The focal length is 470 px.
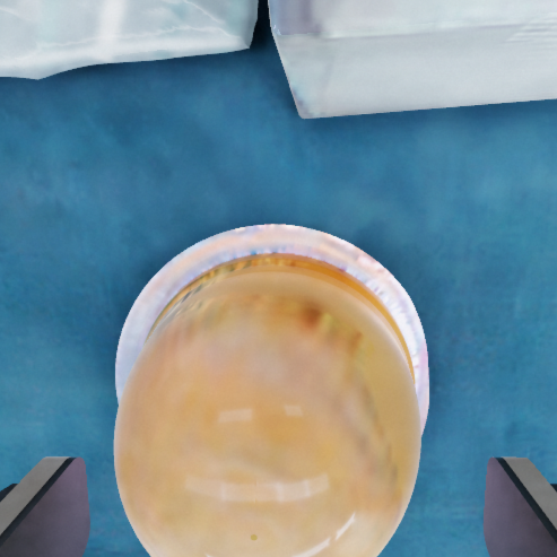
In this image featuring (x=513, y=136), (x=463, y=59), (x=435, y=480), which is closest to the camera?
(x=463, y=59)

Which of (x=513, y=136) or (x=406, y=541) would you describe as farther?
(x=406, y=541)

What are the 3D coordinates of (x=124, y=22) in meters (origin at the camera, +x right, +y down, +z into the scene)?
(-0.033, -0.055, 0.102)

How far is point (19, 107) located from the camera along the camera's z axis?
0.126m

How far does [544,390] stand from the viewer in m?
0.133

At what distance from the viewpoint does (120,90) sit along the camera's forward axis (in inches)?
4.87

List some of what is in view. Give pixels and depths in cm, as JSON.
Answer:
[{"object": "orange dome", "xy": [267, 410], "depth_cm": 8.1}]

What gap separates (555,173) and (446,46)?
2.78 inches

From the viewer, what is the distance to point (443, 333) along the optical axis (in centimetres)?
13.2

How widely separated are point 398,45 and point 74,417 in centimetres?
13.2

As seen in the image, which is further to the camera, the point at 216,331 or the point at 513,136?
the point at 513,136

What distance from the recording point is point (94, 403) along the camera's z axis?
0.143 m

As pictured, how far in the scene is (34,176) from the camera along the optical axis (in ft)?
0.426

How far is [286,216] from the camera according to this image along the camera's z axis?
0.128m

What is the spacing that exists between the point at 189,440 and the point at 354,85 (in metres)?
0.071

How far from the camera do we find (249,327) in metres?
0.092

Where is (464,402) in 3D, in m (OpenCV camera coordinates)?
(0.054, 0.036, 0.136)
